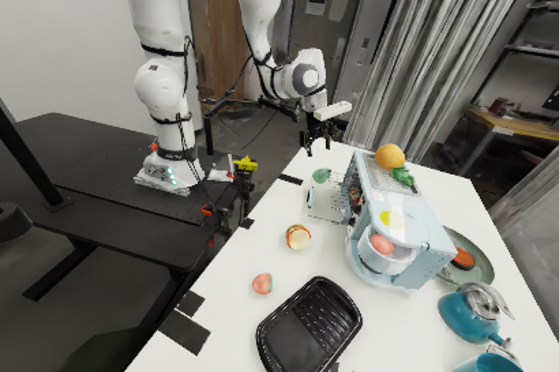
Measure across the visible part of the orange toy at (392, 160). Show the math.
Actual size ≈ 16.3 cm
Edge pixels: (379, 147), (414, 182)
Size in the image = sqrt((414 - 379)^2 + (182 - 147)^2) = 49 px
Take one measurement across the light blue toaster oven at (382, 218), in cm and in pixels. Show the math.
Actual size ≈ 24.9 cm
Edge pixels: (346, 247), (412, 196)
Size in the image = sqrt((412 - 346)^2 + (247 - 196)^2) = 83 px
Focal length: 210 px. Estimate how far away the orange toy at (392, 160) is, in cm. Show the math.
Depth = focal length * actual size / size in the image = 210 * 16.3 / 49 = 69.9 cm
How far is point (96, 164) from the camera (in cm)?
85.0
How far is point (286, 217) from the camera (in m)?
0.785
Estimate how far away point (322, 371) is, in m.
0.422
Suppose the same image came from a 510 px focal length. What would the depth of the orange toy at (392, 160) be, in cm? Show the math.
Depth = focal length * actual size / size in the image = 510 * 16.3 / 49 = 169.7 cm
